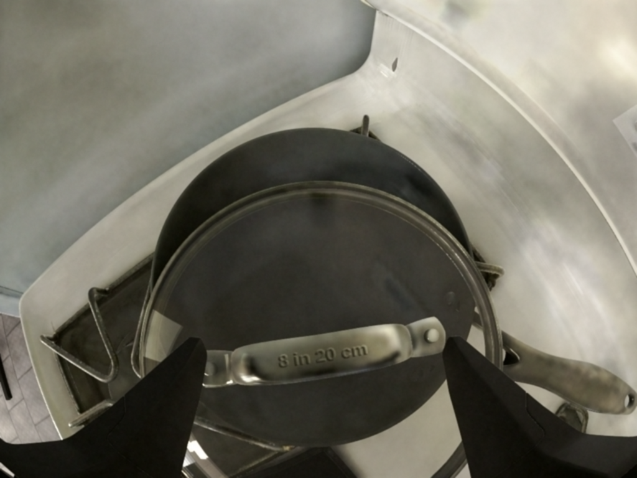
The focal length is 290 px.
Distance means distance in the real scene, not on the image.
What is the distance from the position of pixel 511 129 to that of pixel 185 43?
30.8cm

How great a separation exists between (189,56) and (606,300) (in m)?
0.479

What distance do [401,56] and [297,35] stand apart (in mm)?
120

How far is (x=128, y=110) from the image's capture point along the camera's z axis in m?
0.213

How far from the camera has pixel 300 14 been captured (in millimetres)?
237

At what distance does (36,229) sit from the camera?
219 mm

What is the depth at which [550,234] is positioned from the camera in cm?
23.1

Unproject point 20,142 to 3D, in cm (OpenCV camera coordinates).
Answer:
(-26.2, -8.5, 14.5)

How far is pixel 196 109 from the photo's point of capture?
27.0 cm

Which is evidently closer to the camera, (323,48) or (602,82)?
(602,82)

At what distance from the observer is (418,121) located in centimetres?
30.1

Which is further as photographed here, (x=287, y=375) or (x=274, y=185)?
(x=274, y=185)

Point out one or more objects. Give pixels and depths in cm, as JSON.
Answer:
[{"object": "stove grate", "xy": [491, 269], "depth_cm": 21.2}]

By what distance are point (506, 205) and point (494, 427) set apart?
26.8 cm

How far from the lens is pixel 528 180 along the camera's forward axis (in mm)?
227

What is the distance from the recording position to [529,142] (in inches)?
7.96

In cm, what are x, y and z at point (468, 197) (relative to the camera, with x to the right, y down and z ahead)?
(15.9, -4.4, 27.5)

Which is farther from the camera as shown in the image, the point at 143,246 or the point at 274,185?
the point at 143,246
